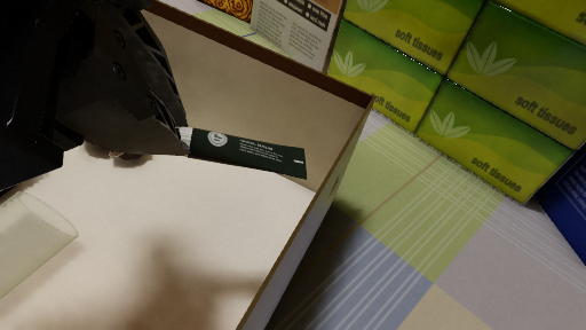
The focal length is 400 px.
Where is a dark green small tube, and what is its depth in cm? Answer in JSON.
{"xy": [220, 146], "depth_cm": 20.5}
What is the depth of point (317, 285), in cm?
30.6
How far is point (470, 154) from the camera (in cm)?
42.3
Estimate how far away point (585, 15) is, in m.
0.303
